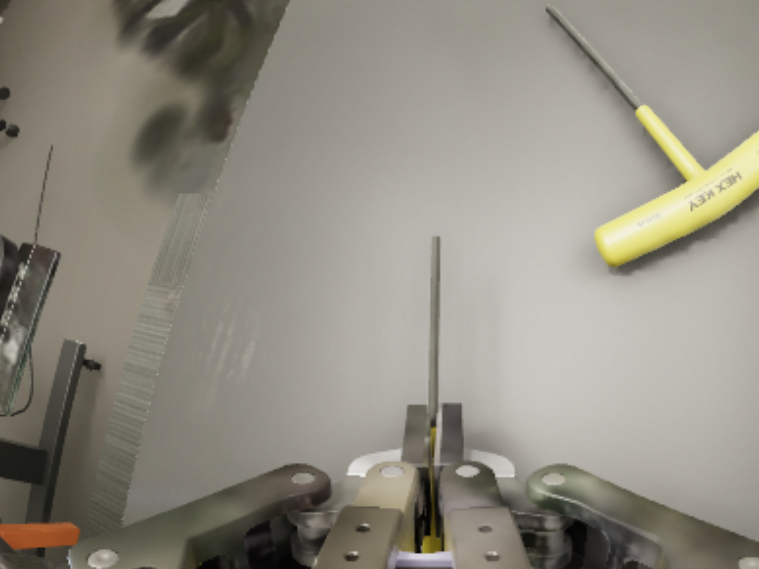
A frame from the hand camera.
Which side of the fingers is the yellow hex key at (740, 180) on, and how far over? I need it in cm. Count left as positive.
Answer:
-9.4
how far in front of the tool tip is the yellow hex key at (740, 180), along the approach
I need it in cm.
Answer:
1.1
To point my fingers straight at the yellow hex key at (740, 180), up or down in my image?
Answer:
up
